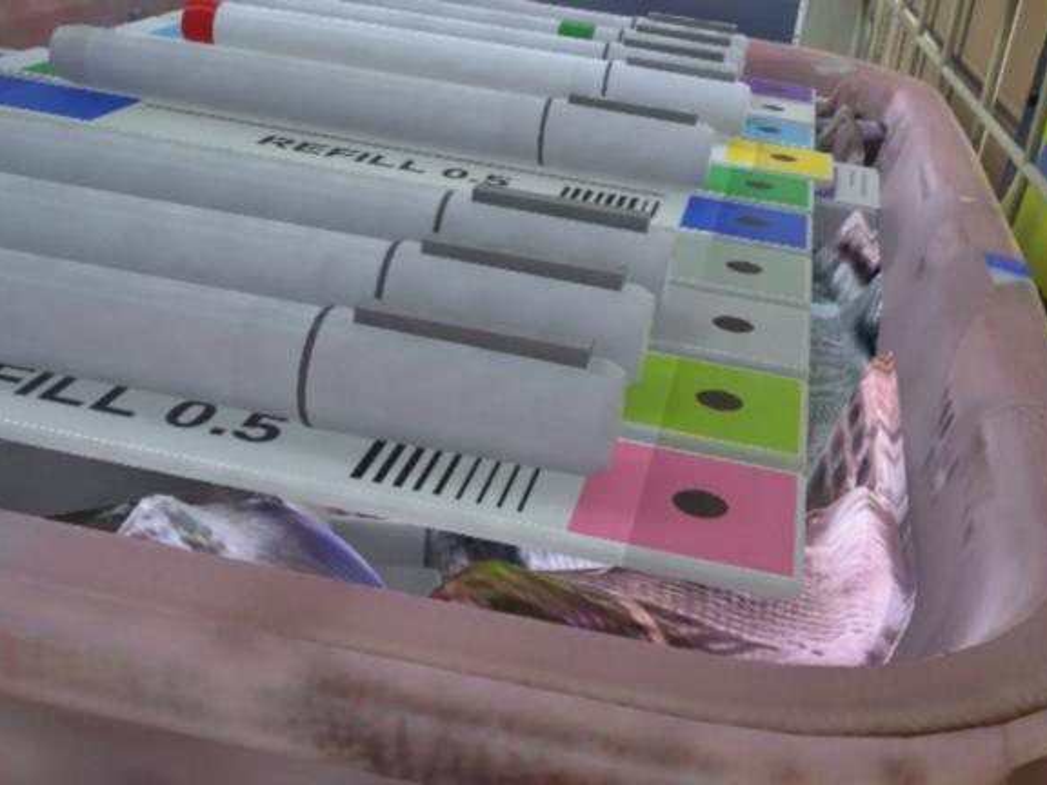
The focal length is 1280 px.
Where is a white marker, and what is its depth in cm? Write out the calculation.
Pixel: (6, 291)
Opposite edges: (50, 372), (71, 261)
Size in the image = √((71 − 50)² + (372 − 261)²) = 113 px
Physical size ≈ 1.3 cm
Distance from the camera = focal length × physical size / size in the image = 1280 × 1.3 / 113 = 14.7 cm
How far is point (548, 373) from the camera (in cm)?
13.6
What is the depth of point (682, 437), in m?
0.158
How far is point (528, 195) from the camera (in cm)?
18.6
